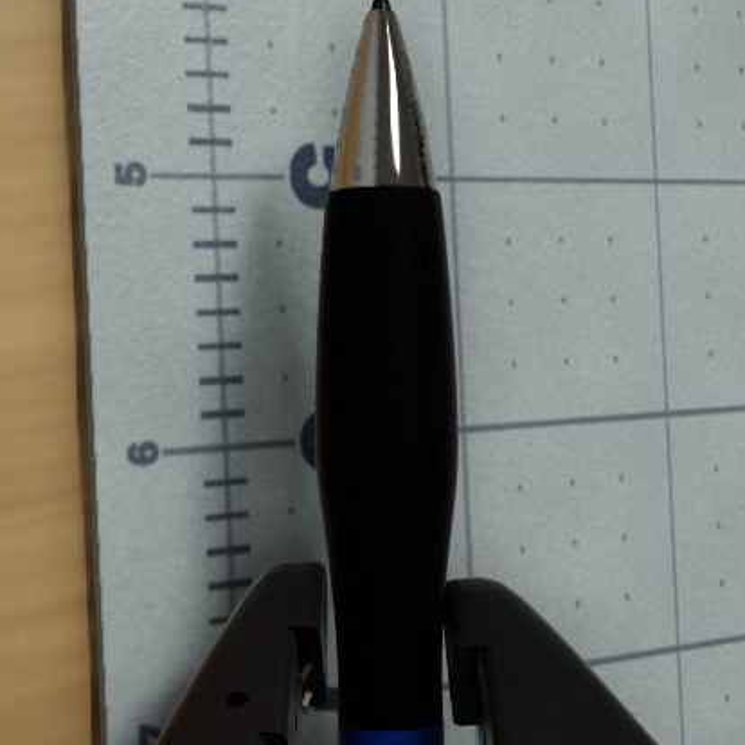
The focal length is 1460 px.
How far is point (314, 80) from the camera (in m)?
0.141
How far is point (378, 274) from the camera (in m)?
0.118
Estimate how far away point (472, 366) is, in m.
0.148
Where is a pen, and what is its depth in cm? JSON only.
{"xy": [375, 538], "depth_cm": 11.7}
